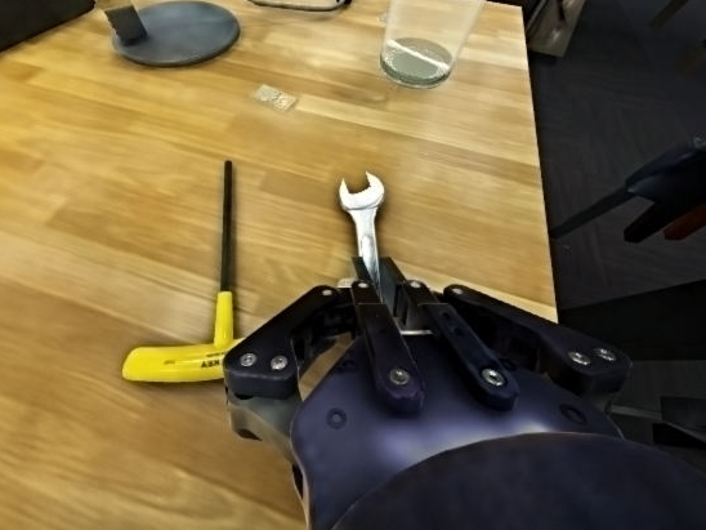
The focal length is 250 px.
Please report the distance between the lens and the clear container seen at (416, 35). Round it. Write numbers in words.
twenty-three centimetres
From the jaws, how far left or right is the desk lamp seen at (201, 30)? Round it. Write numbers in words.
eighteen centimetres left
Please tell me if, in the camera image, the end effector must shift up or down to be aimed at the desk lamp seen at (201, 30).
up
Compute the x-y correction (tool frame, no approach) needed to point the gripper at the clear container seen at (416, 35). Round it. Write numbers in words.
six centimetres right, eighteen centimetres up
